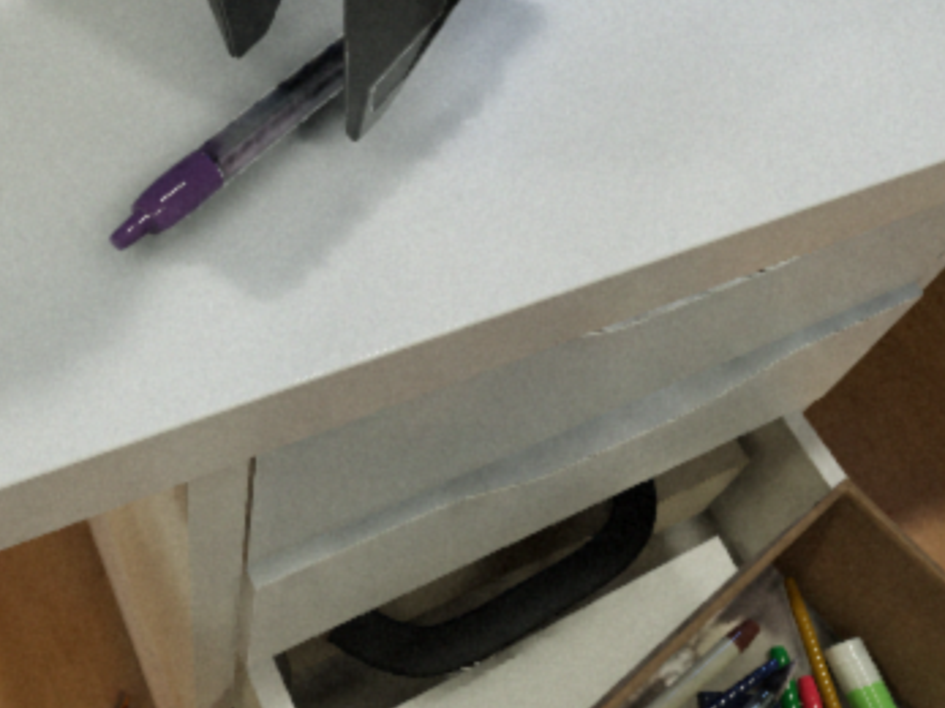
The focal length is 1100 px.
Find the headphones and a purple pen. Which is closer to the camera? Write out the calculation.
Headphones: pixel (567, 584), depth ≈ 55.5 cm
Purple pen: pixel (178, 189), depth ≈ 25.0 cm
Comparison: 25.0 < 55.5
Closer: purple pen
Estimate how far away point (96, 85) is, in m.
0.275
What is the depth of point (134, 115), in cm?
27.2
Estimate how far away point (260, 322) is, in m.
0.247
